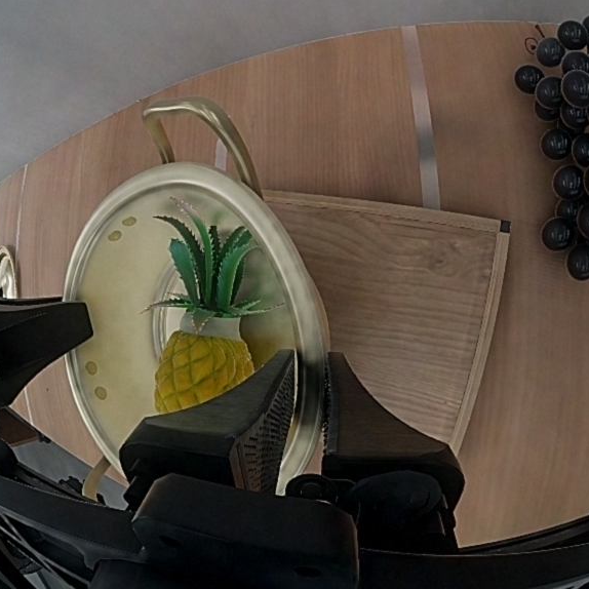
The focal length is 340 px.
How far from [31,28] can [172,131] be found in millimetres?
175

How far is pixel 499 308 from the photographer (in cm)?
18.6

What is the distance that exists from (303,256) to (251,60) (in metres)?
0.19

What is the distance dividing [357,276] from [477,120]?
0.448 feet

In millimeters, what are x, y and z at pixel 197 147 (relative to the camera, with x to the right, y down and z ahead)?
(-89, -127, 272)

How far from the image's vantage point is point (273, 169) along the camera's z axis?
0.24 meters

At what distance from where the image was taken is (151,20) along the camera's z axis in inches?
7.30

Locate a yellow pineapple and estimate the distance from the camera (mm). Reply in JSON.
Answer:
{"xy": [204, 353], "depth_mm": 153}

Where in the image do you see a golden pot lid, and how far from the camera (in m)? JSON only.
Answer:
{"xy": [8, 285], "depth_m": 0.439}

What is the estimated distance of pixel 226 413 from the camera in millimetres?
69

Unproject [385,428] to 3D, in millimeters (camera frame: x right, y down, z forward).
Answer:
(18, 28, 64)

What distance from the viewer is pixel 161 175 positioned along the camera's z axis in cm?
13.9

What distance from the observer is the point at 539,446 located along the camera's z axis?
0.17 meters

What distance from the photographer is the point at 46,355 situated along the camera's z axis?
0.15m

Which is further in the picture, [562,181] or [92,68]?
[92,68]

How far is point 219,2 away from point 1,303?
0.24 metres

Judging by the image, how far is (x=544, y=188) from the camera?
0.17 meters

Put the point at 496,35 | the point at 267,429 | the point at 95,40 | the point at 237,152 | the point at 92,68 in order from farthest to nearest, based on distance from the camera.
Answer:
the point at 92,68 > the point at 95,40 > the point at 496,35 > the point at 237,152 > the point at 267,429

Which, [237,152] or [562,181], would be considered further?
[562,181]
